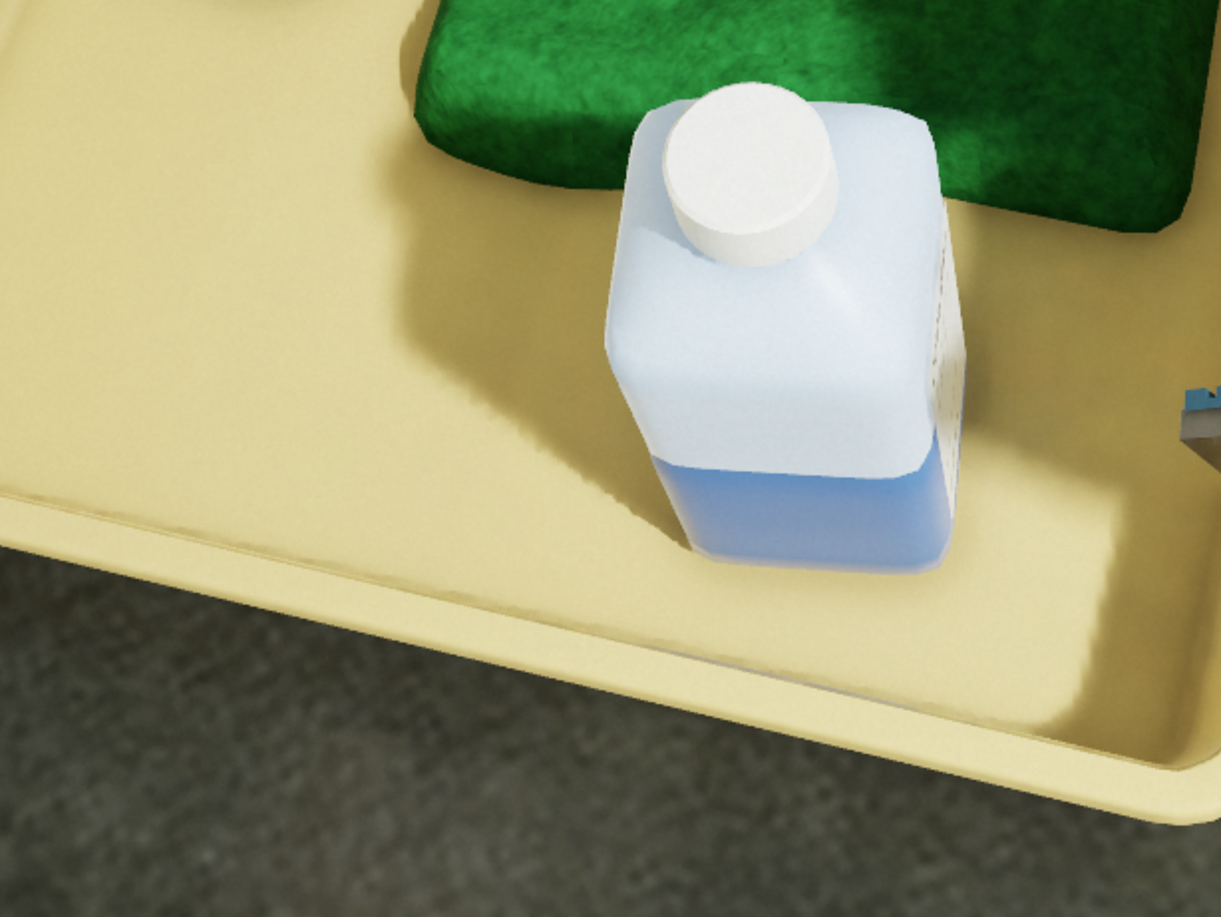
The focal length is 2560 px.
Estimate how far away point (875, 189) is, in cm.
52.2
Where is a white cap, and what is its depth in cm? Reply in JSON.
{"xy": [766, 140], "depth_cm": 50.1}
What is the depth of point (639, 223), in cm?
52.9
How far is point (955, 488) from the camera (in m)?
0.629
